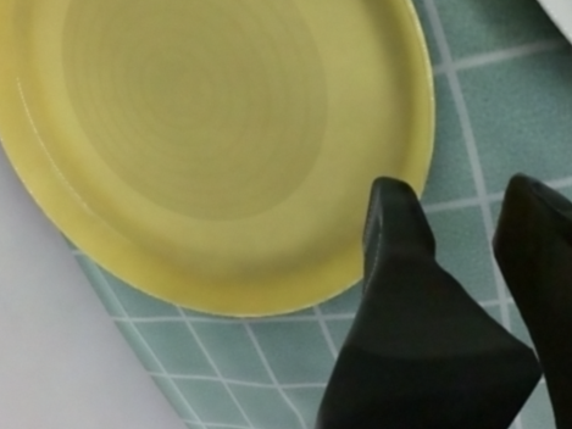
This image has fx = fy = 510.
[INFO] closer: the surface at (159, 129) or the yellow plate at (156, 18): The yellow plate at (156, 18)
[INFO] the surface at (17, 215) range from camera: 23 cm
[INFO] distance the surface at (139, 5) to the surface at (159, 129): 5 cm
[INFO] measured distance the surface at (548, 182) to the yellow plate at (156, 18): 14 cm
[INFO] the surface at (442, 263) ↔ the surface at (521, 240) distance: 7 cm
